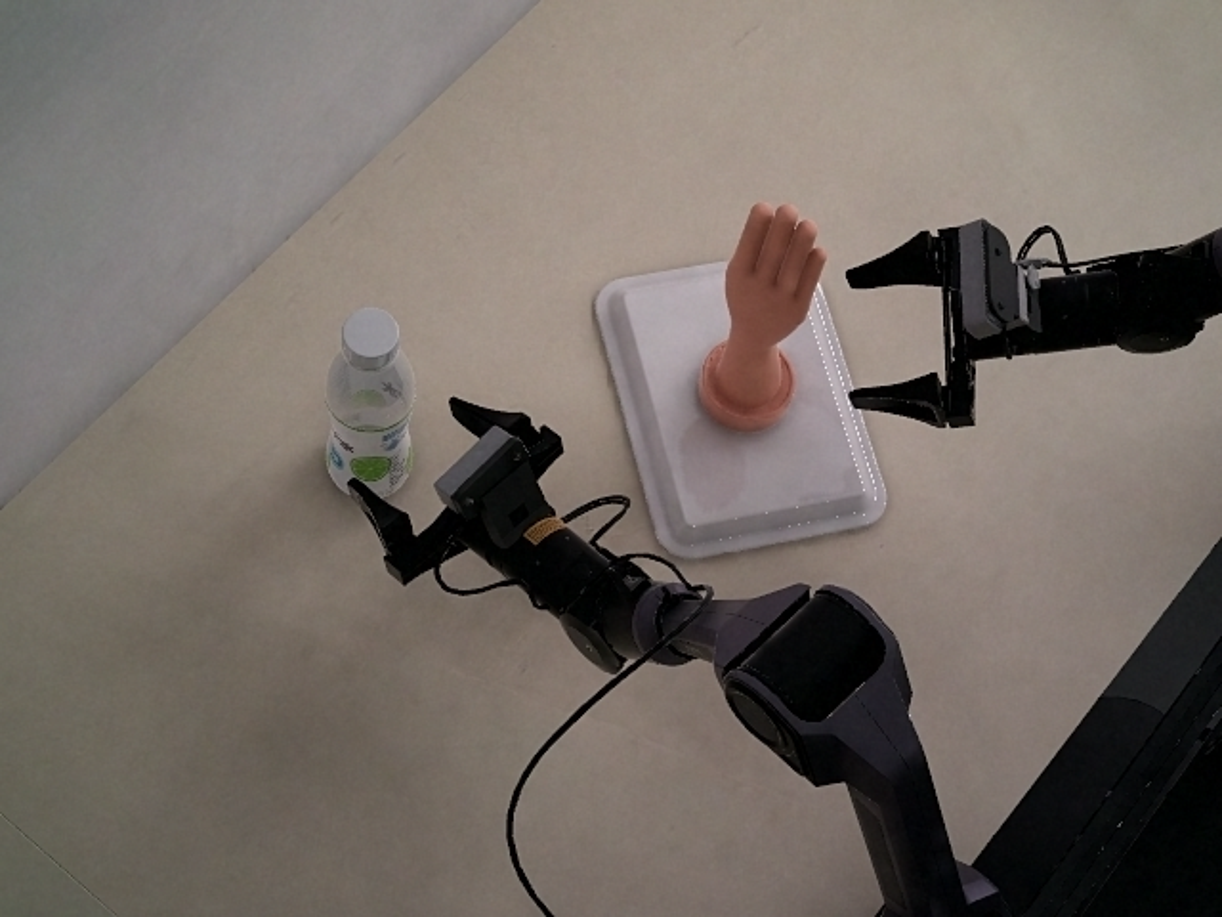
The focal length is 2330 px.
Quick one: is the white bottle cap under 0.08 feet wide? No.
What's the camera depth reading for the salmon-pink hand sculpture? ~5.6 feet.
